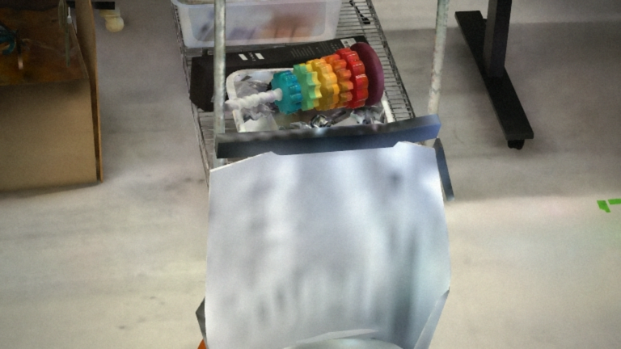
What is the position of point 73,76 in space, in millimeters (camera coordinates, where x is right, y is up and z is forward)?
(-568, 235, 4290)

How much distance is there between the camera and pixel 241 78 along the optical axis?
14.138 ft

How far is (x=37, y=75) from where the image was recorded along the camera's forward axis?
4.30 meters

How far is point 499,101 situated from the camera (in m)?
4.59

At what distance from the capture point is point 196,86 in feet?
14.42

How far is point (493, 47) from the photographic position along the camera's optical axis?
462.8 centimetres

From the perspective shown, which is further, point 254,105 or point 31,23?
point 31,23

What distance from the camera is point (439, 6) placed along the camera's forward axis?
3.99 m

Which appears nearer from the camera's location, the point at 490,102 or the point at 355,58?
the point at 355,58

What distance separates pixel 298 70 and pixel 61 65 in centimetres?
60.2

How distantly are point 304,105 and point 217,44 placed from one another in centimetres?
32.3

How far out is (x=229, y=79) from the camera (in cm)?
428.0

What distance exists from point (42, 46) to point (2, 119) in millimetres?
263

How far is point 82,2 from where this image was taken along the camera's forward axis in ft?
14.16

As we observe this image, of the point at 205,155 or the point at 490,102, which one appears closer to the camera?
the point at 205,155

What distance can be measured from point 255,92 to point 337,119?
207mm

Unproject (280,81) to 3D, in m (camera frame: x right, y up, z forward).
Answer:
(-0.068, 0.216, 4.138)

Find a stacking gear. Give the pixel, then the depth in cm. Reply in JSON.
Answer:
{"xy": [285, 77], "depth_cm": 412.0}
